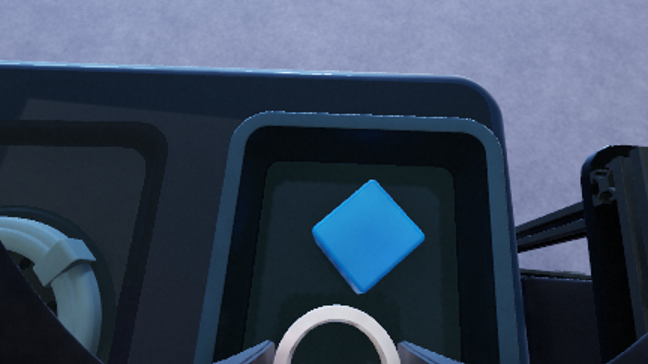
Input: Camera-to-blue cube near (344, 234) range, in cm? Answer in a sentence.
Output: In this image, the depth of the blue cube near (344, 234) is roughly 13.5 cm.
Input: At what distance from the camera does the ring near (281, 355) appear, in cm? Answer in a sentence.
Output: From where the picture was taken, the ring near (281, 355) is about 11.9 cm away.
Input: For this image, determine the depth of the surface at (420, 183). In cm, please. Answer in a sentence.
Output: The distance between the lens and the surface at (420, 183) is 17.4 cm.
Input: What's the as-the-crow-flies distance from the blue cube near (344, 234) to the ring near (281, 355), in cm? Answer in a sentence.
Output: A straight line from the blue cube near (344, 234) to the ring near (281, 355) would be 4.4 cm long.
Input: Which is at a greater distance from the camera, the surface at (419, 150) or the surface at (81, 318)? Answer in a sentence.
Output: From the camera's viewpoint, the farther of the surface at (419, 150) and the surface at (81, 318) is the surface at (419, 150).
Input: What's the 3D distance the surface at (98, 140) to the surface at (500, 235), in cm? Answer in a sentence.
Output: The vector from the surface at (98, 140) to the surface at (500, 235) has a length of 15.6 cm.
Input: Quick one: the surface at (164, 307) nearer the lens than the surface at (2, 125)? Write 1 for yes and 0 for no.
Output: 1
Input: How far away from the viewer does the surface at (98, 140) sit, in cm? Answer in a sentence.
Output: Measured from the camera, the surface at (98, 140) is 15.0 cm away.
